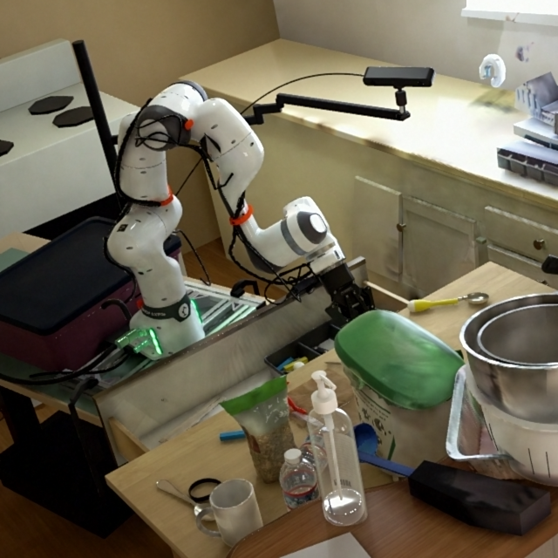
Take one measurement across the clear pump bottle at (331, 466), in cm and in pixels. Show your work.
True size: about 6.9 cm
Edges: (316, 469), (359, 461)
Size in the image = sqrt((359 - 316)^2 + (469 - 461)^2) = 44 px
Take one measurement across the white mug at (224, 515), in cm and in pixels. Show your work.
True size: about 11.5 cm
Edges: (201, 532), (255, 495)
Size in the image = sqrt((255 - 201)^2 + (532 - 495)^2) = 65 px
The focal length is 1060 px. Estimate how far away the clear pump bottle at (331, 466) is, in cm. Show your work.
Depth = focal length * true size / size in the image = 1060 * 6.9 / 44 = 166.2 cm
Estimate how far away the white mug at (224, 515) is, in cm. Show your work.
Depth = focal length * true size / size in the image = 1060 * 11.5 / 65 = 187.5 cm
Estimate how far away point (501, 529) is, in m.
1.566
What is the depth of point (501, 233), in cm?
305.1
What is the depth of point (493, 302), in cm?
240.9
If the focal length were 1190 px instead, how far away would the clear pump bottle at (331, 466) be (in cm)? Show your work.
Depth = focal length * true size / size in the image = 1190 * 6.9 / 44 = 186.6 cm
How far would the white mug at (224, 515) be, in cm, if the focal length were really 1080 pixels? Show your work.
Depth = focal length * true size / size in the image = 1080 * 11.5 / 65 = 191.1 cm
